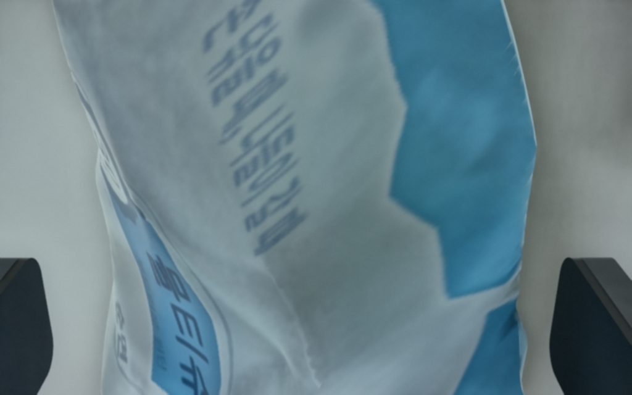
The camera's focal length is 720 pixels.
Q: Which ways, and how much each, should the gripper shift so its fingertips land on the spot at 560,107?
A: right by 0.052 metres, up by 0.023 metres and forward by 0.032 metres
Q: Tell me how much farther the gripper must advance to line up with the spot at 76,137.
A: about 0.032 metres
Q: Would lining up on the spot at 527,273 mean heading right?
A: yes
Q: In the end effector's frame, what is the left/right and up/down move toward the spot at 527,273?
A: right by 0.050 metres and down by 0.015 metres
